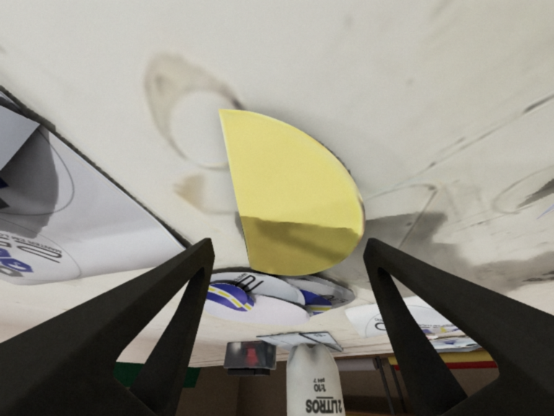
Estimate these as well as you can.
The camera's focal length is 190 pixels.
Compute the depth of the white plastic bottle at pixel (303,390) in camera coordinates. Answer in cm. Return JSON.
=> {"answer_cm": 37.2}
Depth reading at pixel (20,139), in cm? Return JSON.
=> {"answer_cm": 7.7}
Along the viewing direction, how far away is the folded yellow half-round sticker at pixel (293,207), in cm? Return JSON.
=> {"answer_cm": 9.6}
I want the one farther from the camera, the narrow light grey plate at pixel (294,340) or pixel (250,193). Return JSON.
=> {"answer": "narrow light grey plate at pixel (294,340)"}
Please identify which of pixel (56,245) and pixel (47,220) is nearest the camera. Return JSON.
=> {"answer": "pixel (47,220)"}
